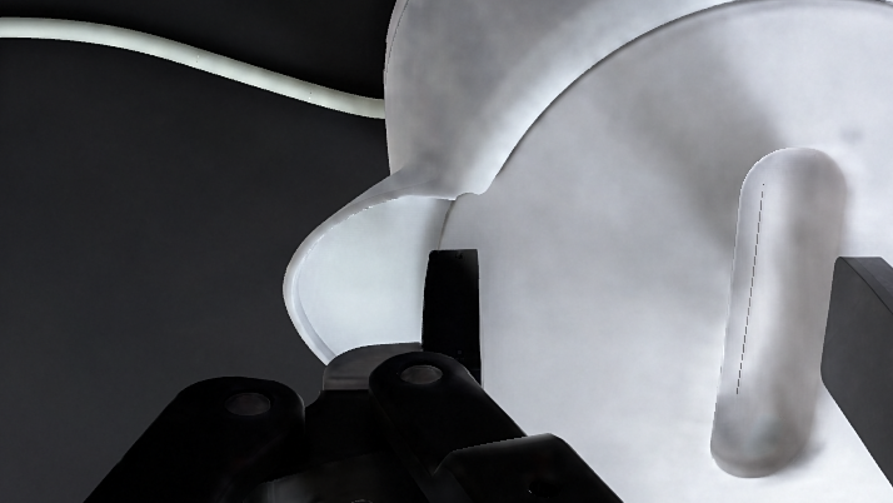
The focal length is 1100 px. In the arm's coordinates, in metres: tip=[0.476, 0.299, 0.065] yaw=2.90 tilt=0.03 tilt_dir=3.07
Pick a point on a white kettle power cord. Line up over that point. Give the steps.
White kettle power cord: pixel (80, 33)
Where the gripper would land: (639, 284)
Error right in the picture: about -0.137 m
Error up in the picture: about 0.007 m
Picture right, in the arm's axes = (cos(yaw), sin(yaw)) = (cos(2.90), sin(2.90)) = (-0.971, 0.239)
Picture up, in the arm's axes = (-sin(yaw), cos(yaw)) = (-0.239, -0.971)
Move = error right * picture right + error up * picture up = -0.137 * (-0.971, 0.239) + 0.007 * (-0.239, -0.971) = (0.131, -0.040) m
New position = tip + move = (0.476, 0.299) + (0.131, -0.040) = (0.607, 0.259) m
Distance to move = sqrt(0.131^2 + (-0.040)^2) = 0.137 m
Lined up to begin with (within 0.02 m)? 0.137 >= 0.02, so no
